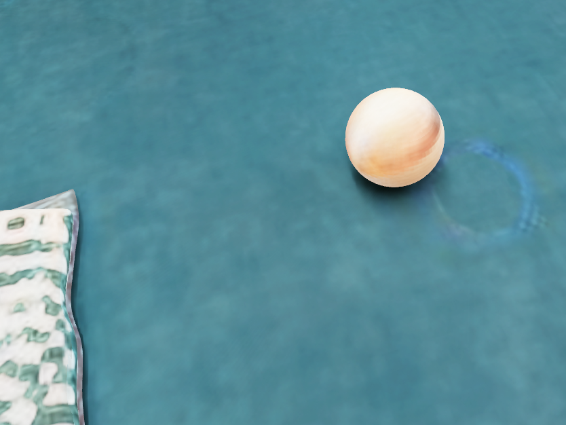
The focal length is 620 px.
I'm about to grab the cream-orange ball. How wide is it? Roughly is fine. Answer: Something like 6 centimetres.
